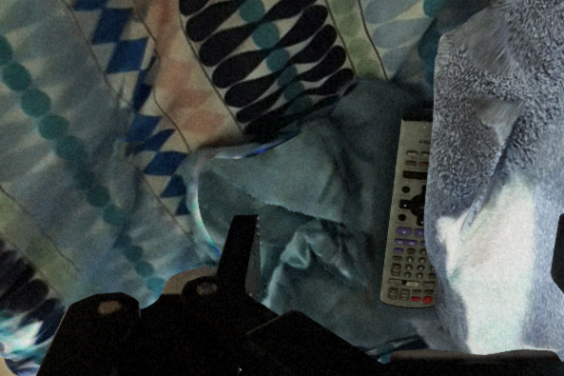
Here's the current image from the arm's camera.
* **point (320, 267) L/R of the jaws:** left
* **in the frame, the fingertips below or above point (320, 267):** above
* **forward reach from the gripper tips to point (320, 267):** 27.8 cm
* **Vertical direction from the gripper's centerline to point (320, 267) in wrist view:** down
